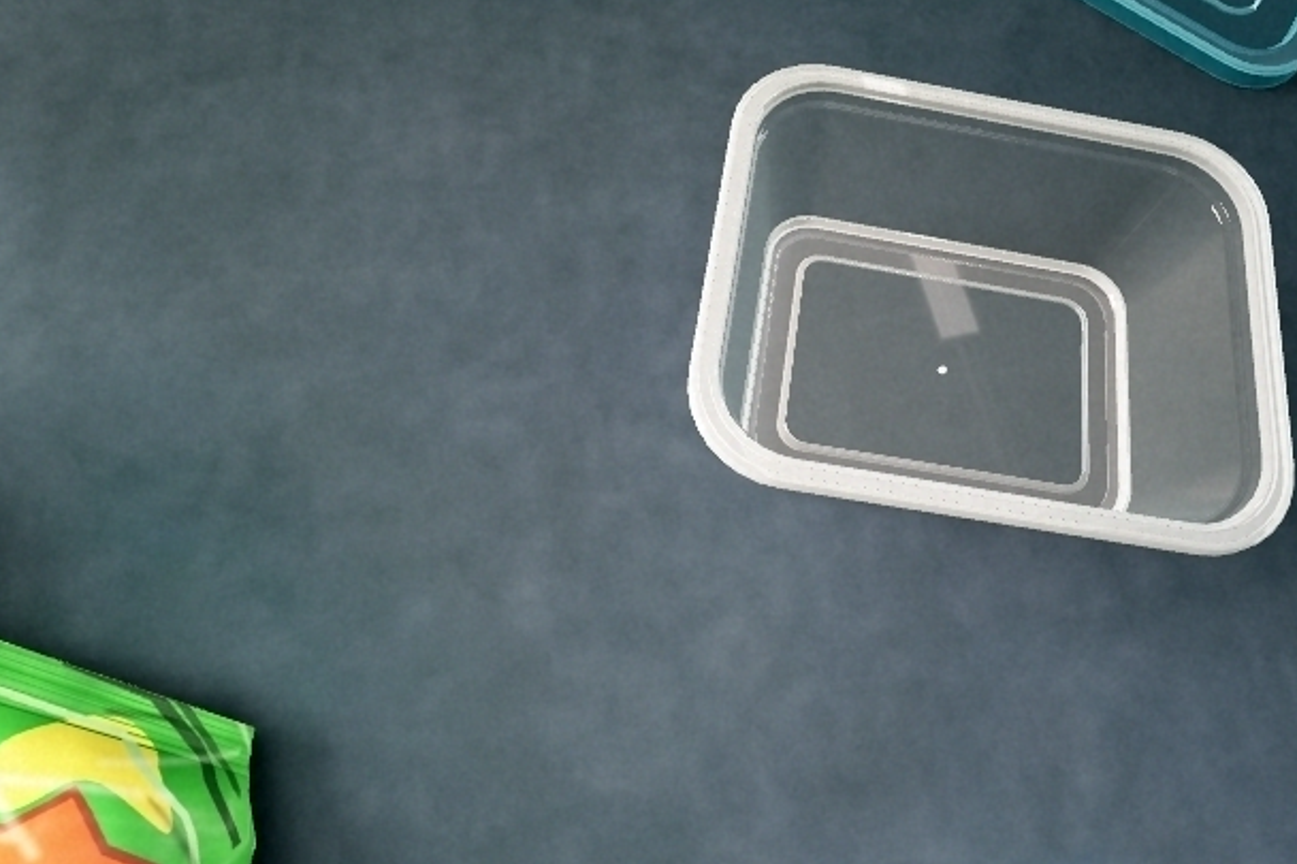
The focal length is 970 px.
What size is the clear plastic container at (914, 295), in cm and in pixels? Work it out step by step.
Real span ≈ 14.3 cm
Edge pixels: (708, 260), (1281, 356)
Span in pixels = √((1281 − 708)² + (356 − 260)²) = 581 px
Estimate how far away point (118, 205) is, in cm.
27.6
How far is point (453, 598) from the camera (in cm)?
24.6
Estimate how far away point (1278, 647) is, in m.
0.270
